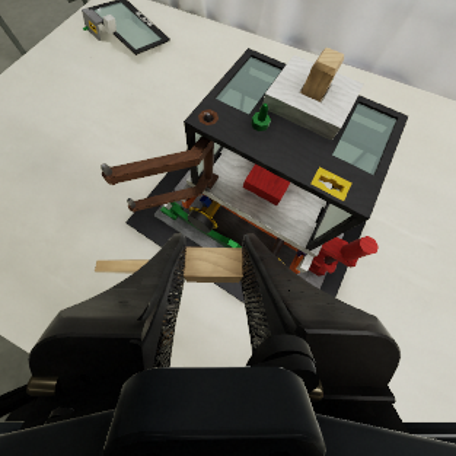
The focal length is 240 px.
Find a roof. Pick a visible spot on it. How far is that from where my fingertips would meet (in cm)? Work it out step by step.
Where the fingertips would meet: at (213, 251), depth ≈ 12.1 cm
Roof: at (353, 143), depth ≈ 18.5 cm
Forward = object depth - fingertip depth = 18.5 - 12.1 = 6.4 cm
Right of the fingertips ≈ 10.6 cm
Down from the fingertips ≈ -6.9 cm
Straight-line distance = √(forward² + right² + down²) = √(6.4² + 10.6² + (-6.9)²) = 14.2 cm
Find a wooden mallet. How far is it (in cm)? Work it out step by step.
Location: (200, 265)
Opposite edges: (213, 247), (213, 282)
Apparent size = 282 - 247 = 35 px
True size ≈ 1.7 cm
Depth = focal length × true size / apparent size = 240 × 1.7 / 35 = 11.7 cm
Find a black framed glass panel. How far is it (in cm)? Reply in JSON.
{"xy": [127, 22], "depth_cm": 51.3}
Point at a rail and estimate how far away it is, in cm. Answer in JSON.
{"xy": [177, 211], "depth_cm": 33.5}
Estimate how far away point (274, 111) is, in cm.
19.1
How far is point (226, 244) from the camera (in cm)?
31.8
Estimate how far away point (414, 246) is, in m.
0.360
